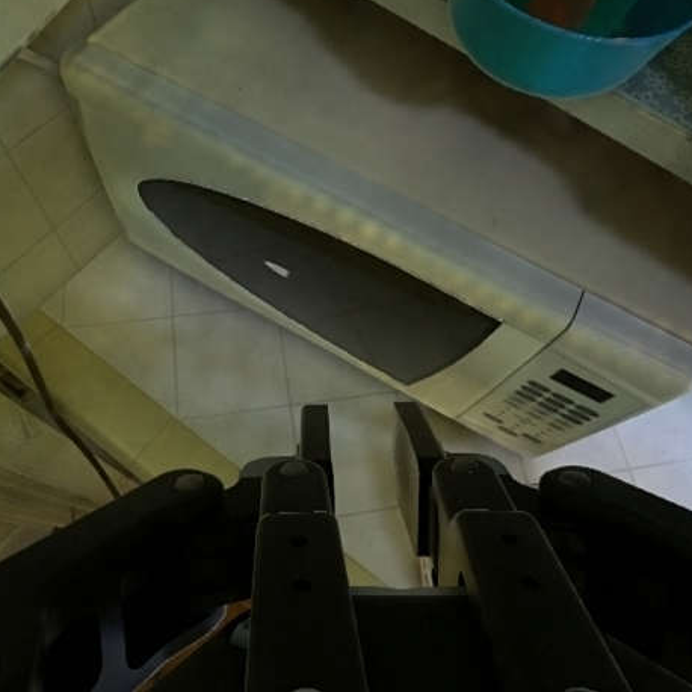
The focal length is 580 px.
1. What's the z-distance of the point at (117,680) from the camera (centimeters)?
Looks like 8.9 cm.
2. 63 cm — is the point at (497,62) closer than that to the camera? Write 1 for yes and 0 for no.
1
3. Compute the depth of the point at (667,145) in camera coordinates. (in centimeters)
It's about 28.7 cm away.
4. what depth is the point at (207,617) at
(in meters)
Looks like 0.104 m.
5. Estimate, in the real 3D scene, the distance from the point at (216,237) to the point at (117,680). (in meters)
Around 0.413 m.
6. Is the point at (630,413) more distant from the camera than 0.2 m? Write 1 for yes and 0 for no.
1
